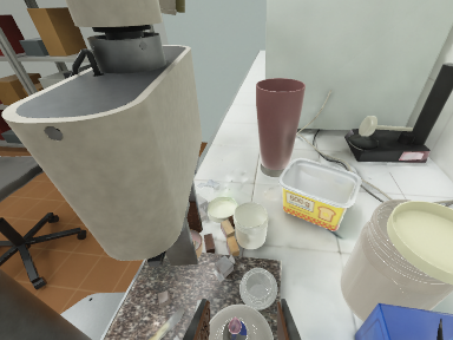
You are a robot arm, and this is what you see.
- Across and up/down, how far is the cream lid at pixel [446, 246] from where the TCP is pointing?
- right 7.2 inches / up 1.7 inches
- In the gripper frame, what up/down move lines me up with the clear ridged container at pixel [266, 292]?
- down 1.9 inches
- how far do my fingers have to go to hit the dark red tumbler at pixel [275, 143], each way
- right 2.3 inches / up 6.9 inches / forward 11.3 inches
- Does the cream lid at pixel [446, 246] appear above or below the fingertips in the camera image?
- above
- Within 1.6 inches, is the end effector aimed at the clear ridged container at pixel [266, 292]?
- no
